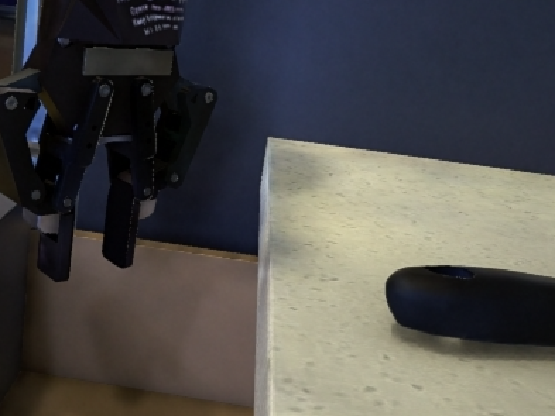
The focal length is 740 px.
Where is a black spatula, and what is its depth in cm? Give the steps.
Position in the image: (446, 294)
Opposite edges: (506, 345), (514, 271)
Apparent span = sqrt((514 - 506)^2 + (345 - 271)^2) = 74 px
Actual span ≈ 2.4 cm
Depth = focal length * actual span / apparent span = 740 * 2.4 / 74 = 24.0 cm
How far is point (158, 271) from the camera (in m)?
0.514
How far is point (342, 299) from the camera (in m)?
0.271
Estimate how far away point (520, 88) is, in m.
0.504
